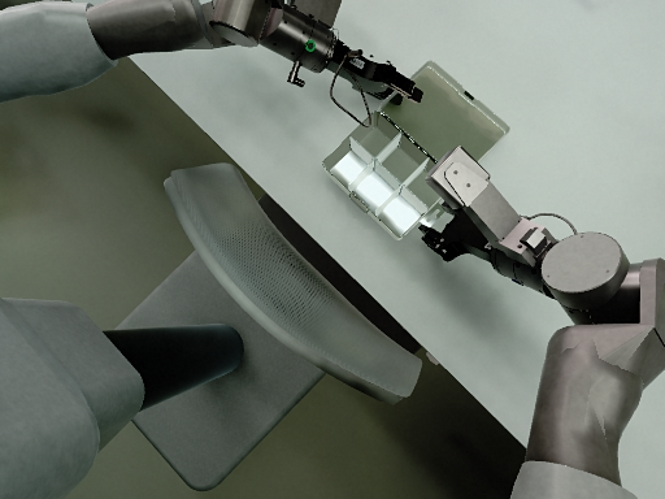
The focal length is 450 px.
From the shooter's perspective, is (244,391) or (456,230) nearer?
(456,230)

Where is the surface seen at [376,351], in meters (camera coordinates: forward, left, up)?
(0.619, -0.059, -0.139)

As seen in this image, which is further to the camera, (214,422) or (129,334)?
(214,422)

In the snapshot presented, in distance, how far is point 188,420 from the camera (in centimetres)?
114.5

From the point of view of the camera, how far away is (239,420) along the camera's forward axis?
113.7cm

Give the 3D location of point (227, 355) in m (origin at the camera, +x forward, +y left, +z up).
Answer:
(1.023, 0.236, -0.239)

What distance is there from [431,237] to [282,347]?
2.177 feet

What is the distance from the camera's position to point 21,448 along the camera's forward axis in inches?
11.78

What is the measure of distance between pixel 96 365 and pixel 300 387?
711 millimetres

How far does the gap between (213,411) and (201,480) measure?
6.52 inches

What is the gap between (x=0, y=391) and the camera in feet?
1.051

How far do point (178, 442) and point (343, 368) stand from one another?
32.04 inches

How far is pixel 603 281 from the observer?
0.367 m

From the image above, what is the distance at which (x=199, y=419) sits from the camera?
1144 millimetres

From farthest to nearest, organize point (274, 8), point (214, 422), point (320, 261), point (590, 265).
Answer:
point (214, 422)
point (320, 261)
point (274, 8)
point (590, 265)

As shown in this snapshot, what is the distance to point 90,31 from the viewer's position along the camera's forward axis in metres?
0.499

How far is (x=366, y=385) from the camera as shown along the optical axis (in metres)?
0.517
